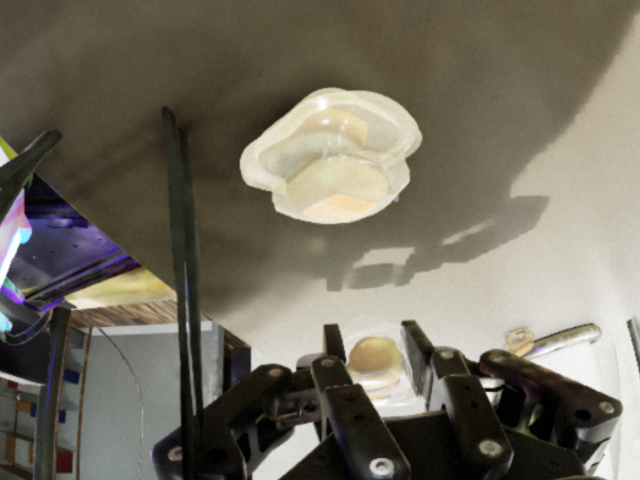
Between the silver paper towel holder at (x=587, y=332) and the translucent plastic container at (x=315, y=164), which is at greater depth?

silver paper towel holder

Would you say the spot at (x=591, y=304) sits under 60 centimeters away from the camera? (Y/N)

Y

Order the spot at (x=590, y=366) and the spot at (x=36, y=142) by distance to the camera: which is closest?

spot at (x=36, y=142)

Does the spot at (x=240, y=212) appear deeper in the image than the spot at (x=477, y=43)? (Y/N)

Y

Is the distance from the camera to the spot at (x=132, y=216) smaller than the distance from the camera to the spot at (x=373, y=464)? (Y/N)

N

